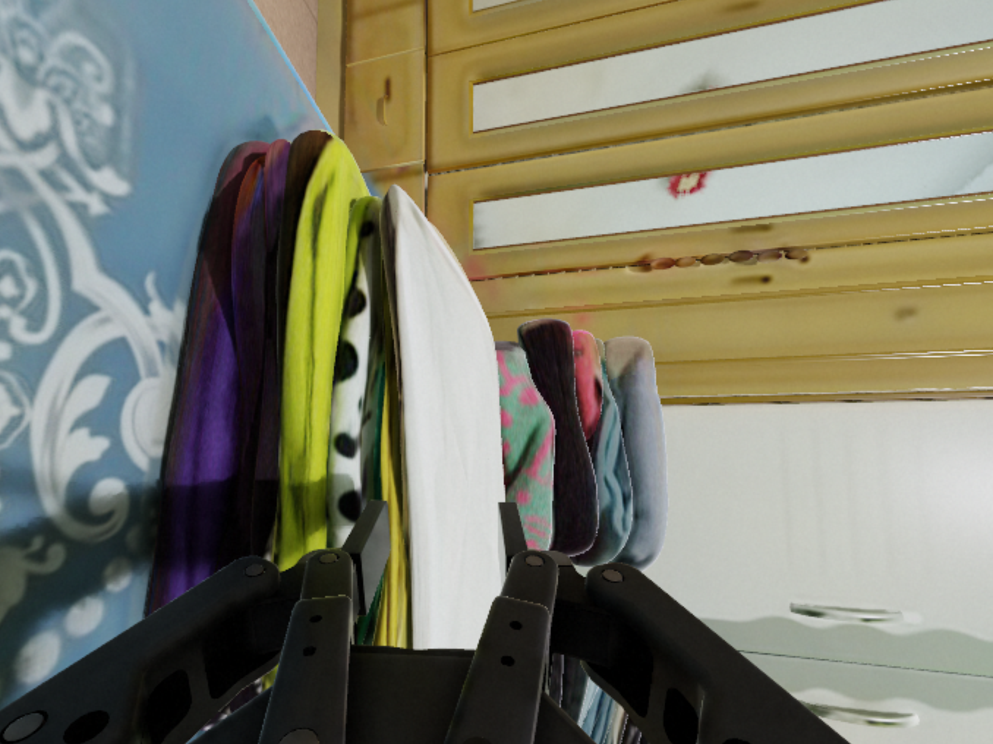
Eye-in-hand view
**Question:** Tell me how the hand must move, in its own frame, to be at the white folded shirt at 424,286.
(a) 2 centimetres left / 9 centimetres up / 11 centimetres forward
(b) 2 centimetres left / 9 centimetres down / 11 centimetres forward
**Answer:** a

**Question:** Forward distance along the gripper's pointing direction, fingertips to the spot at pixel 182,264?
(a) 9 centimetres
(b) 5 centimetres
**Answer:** a

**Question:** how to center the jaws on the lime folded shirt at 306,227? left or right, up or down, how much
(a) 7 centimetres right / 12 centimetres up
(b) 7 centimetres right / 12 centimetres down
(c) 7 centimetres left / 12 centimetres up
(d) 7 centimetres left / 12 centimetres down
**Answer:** c

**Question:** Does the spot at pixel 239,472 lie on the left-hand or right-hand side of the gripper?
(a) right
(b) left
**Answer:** b

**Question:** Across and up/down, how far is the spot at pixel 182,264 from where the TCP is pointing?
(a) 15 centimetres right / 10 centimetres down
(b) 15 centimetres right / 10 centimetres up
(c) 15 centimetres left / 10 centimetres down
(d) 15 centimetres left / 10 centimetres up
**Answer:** d

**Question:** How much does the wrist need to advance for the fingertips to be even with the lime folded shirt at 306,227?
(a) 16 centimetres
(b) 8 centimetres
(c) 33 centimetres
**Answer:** b

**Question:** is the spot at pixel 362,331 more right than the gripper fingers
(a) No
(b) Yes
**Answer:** a

